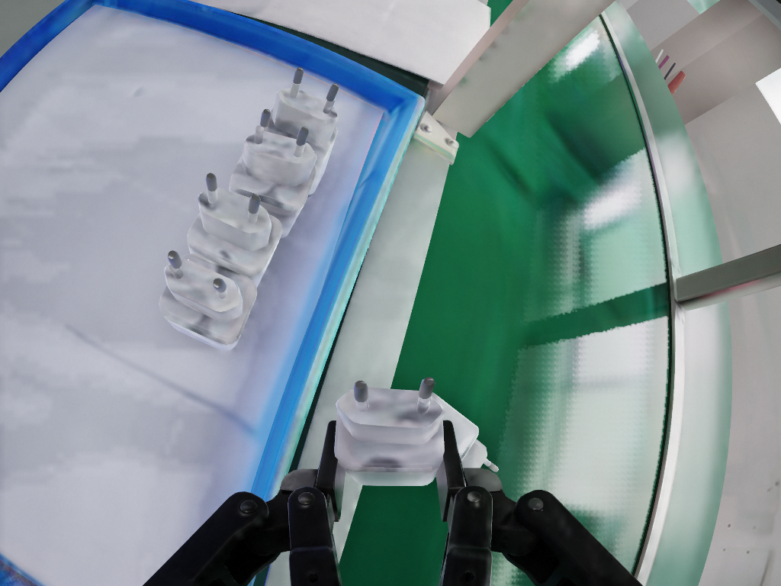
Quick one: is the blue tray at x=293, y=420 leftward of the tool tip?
Yep

